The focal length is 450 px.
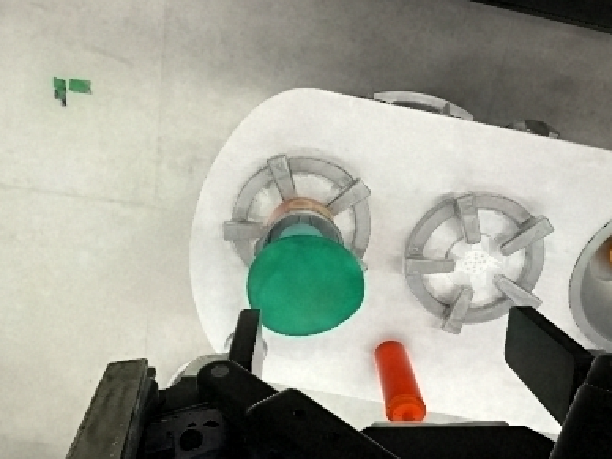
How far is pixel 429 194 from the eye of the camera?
424 mm

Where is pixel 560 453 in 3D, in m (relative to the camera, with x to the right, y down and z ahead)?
(0.044, 0.039, 0.078)

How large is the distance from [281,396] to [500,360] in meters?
0.444

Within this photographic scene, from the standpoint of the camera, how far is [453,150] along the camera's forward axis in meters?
0.413

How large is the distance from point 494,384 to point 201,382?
0.453 meters

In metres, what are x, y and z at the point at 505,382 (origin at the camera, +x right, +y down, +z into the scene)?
(0.213, 0.164, 0.477)

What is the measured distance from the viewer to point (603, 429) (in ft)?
0.273

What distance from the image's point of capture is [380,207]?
42.6 cm

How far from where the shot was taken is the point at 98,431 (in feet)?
0.271

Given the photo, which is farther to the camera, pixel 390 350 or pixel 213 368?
pixel 390 350

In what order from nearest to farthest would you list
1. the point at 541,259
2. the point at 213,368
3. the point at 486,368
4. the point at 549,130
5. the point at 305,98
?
the point at 213,368 → the point at 305,98 → the point at 541,259 → the point at 486,368 → the point at 549,130

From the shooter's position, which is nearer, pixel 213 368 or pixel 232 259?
pixel 213 368

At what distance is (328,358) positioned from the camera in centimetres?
46.7

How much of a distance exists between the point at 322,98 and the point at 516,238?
21.6 cm

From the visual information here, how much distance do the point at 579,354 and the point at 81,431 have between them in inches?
4.84

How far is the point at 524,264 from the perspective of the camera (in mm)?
440

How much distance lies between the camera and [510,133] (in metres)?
0.410
